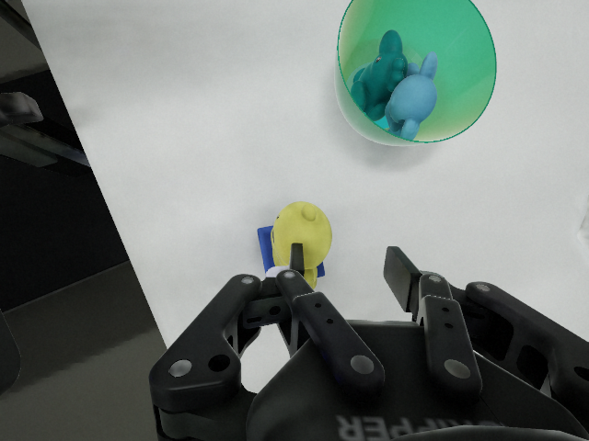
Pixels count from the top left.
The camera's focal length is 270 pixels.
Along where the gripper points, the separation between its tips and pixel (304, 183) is 0.15 m.
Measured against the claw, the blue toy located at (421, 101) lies right.
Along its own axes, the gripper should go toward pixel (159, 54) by 0.17 m to the left and 0.15 m up.
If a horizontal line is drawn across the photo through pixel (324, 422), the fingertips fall above it.
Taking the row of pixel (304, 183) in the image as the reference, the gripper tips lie below it.
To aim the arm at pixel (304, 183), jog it 0.02 m to the left and 0.02 m up.
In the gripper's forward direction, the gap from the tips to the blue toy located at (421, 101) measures 0.10 m.
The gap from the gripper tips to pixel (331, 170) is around 0.16 m.
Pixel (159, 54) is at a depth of 0.29 m.
